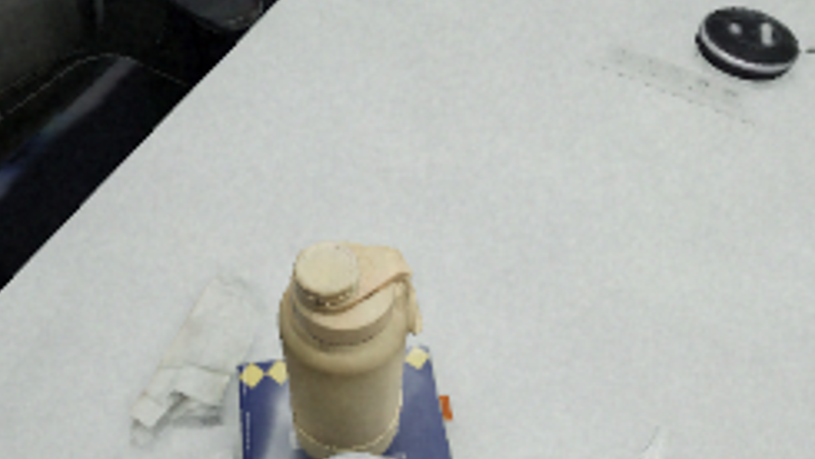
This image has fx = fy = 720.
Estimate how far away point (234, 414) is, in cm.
69.0
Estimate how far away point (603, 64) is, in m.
1.012
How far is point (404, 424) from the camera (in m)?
0.645
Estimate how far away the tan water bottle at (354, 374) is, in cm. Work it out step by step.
Physical span ≈ 8.0 cm
Endpoints: (286, 374), (401, 374)
Span in the image = 401 - 286 = 115 px
Depth = focal length * physical span / span in the image = 720 * 8.0 / 115 = 50.1 cm
